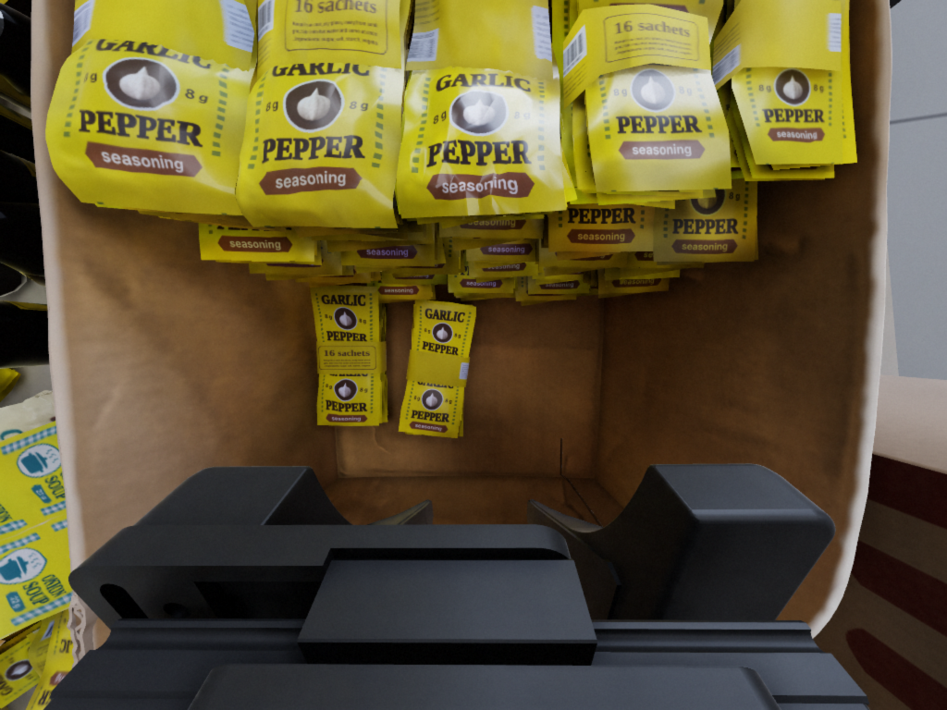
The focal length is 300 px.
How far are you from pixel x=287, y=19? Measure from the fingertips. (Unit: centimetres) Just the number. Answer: 24
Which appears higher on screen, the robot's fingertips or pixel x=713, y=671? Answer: the robot's fingertips
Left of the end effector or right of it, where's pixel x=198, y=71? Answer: left
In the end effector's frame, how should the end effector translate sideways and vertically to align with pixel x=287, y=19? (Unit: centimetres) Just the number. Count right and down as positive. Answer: (-8, -21)
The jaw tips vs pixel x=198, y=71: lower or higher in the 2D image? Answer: lower
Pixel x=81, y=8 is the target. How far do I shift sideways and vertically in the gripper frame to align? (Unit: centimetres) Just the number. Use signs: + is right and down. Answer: (-17, -21)
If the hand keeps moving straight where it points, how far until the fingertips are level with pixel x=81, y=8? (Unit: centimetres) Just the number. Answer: 6
